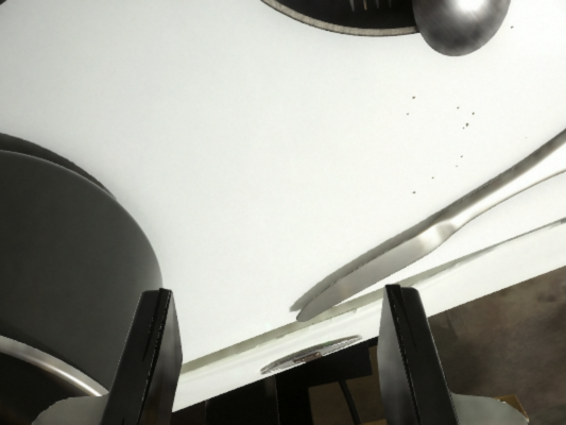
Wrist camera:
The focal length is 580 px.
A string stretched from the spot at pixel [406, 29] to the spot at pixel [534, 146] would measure 5 inches.
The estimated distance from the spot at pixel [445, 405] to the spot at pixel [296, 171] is 10 inches.
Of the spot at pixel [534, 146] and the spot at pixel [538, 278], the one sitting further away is the spot at pixel [538, 278].
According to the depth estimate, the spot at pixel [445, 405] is 4 inches from the camera.
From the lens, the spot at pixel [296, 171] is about 13 inches away.
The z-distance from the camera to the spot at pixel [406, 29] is 10 inches.
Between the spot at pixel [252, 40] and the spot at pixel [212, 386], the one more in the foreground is the spot at pixel [252, 40].
